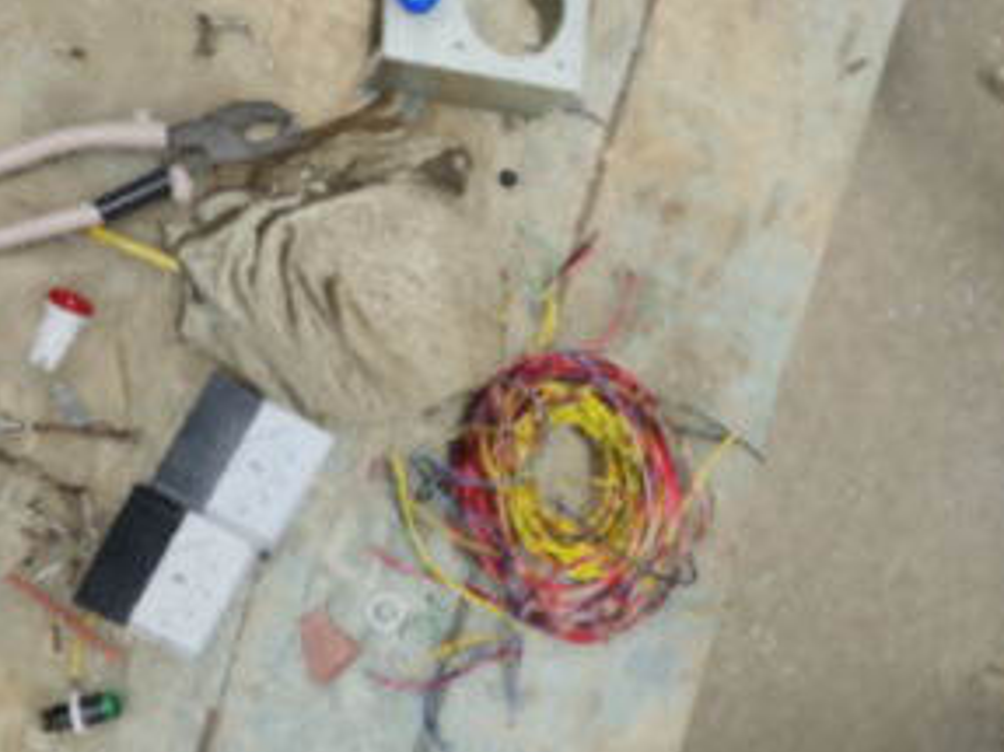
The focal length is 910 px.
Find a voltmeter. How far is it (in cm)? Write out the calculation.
Position in the image: (232, 428)
Endpoints: (180, 430), (301, 500)
Size in the image = √((301 - 180)² + (500 - 430)²) = 140 px
Real size ≈ 8.8 cm
Distance from the camera = focal length × real size / size in the image = 910 × 8.8 / 140 = 57.2 cm
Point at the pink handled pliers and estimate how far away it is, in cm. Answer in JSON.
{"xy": [236, 117], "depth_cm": 58.5}
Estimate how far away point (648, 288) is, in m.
0.718
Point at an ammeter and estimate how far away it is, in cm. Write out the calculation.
Position in the image: (131, 578)
Endpoints: (105, 541), (230, 608)
Size in the image = √((230 - 105)² + (608 - 541)²) = 142 px
Real size ≈ 8.9 cm
Distance from the camera = focal length × real size / size in the image = 910 × 8.9 / 142 = 57.0 cm
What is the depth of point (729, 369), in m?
0.755
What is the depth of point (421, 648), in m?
0.700
